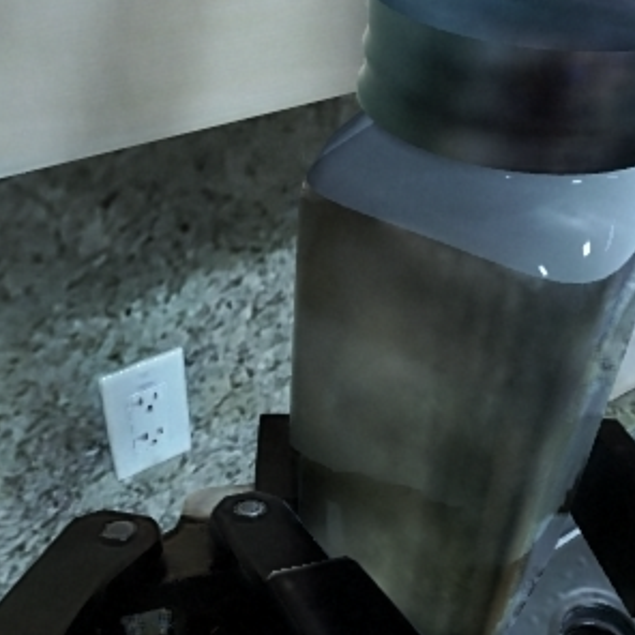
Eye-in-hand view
Input: Which one is closer to the lens, point (65, 63) or point (524, 573), in this image?
Output: point (524, 573)
Input: Which one is closer to the lens, point (475, 69) or point (80, 123), in this image?
Output: point (475, 69)
Input: Which one is closer to the lens, point (82, 123) or point (599, 95), in this image?
Output: point (599, 95)
